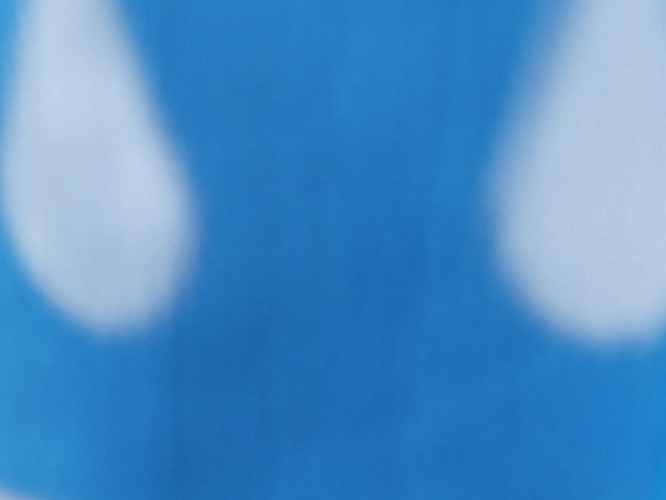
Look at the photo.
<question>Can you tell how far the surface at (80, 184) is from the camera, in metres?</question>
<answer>around 0.032 m</answer>
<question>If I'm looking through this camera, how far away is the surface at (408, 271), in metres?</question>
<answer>around 0.029 m</answer>
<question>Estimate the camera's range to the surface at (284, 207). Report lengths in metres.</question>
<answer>around 0.030 m</answer>
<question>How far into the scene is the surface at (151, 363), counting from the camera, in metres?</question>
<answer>around 0.033 m</answer>
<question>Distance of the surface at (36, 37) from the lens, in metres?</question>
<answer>around 0.031 m</answer>
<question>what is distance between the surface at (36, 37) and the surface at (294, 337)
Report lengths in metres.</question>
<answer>around 0.014 m</answer>
